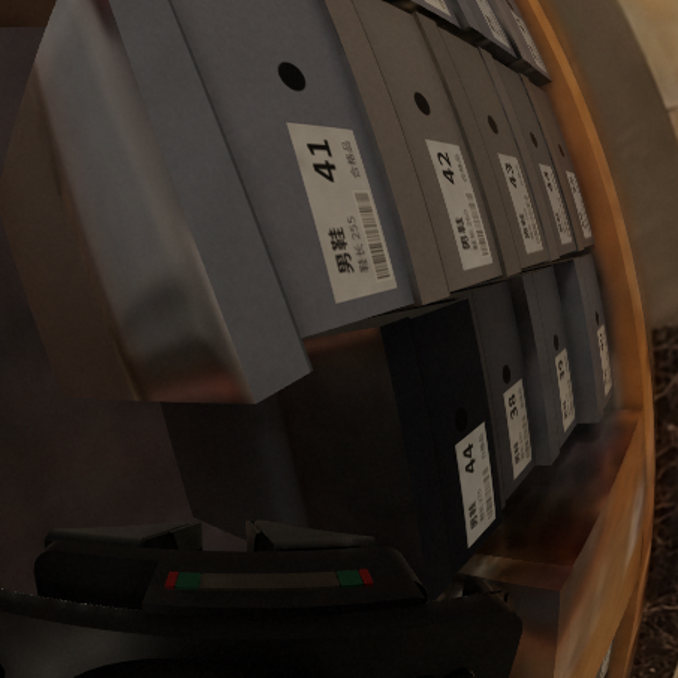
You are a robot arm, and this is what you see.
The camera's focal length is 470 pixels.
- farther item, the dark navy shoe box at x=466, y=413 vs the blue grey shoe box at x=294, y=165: the dark navy shoe box
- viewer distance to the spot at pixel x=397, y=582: 2.8 inches
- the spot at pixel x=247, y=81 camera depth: 7.1 inches
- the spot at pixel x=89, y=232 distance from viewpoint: 8.4 inches
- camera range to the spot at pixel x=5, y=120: 23.3 inches
